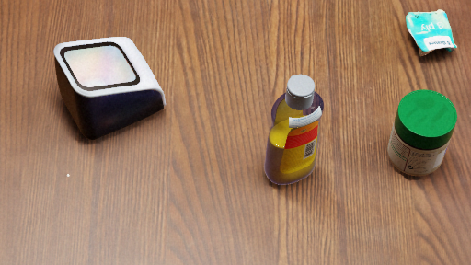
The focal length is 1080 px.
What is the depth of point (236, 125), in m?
1.297
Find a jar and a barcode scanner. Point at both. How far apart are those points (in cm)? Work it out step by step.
Jar: at (417, 161), depth ≈ 123.3 cm
Barcode scanner: at (101, 73), depth ≈ 128.5 cm
Offset across the image ≈ 38.3 cm
Depth offset = 128.5 - 123.3 = 5.2 cm
Distance = √(offset across the image² + depth offset²) = √(38.3² + 5.2²) = 38.7 cm
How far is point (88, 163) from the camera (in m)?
1.257
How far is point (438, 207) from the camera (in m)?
1.240
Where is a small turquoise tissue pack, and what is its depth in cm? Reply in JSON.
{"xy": [428, 39], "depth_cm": 135.3}
